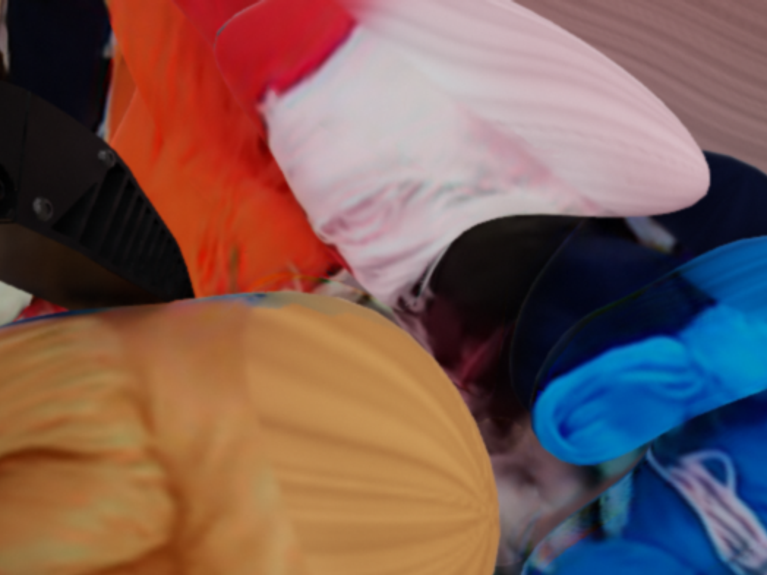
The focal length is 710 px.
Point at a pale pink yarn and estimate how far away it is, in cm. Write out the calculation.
Position in the image: (470, 92)
Opposite edges: (283, 173), (605, 56)
Size in pixels = √((605 - 283)² + (173 - 56)²) = 343 px
True size ≈ 14.4 cm
Depth = focal length · true size / size in pixels = 710 · 14.4 / 343 = 29.8 cm
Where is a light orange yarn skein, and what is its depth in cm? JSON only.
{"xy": [356, 461], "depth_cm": 14.9}
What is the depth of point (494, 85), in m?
0.272
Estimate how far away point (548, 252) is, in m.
0.320
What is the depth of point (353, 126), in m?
0.294
